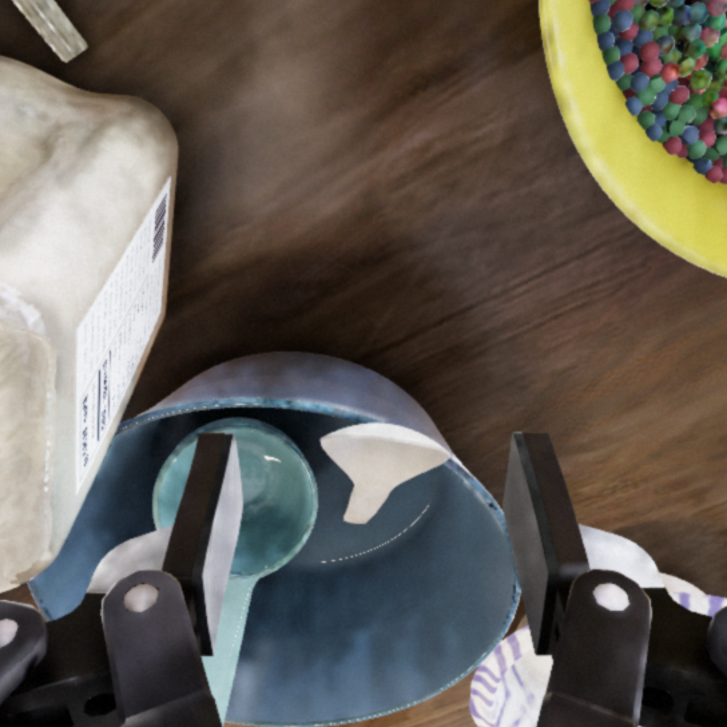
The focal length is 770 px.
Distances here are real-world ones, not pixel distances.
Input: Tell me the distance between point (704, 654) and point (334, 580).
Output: roughly 25.8 cm
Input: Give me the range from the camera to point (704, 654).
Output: roughly 11.3 cm
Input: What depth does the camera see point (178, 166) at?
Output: roughly 25.4 cm
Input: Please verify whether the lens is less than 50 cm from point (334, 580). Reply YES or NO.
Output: YES
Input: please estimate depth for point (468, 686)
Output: roughly 42.1 cm
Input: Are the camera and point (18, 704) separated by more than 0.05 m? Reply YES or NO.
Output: YES
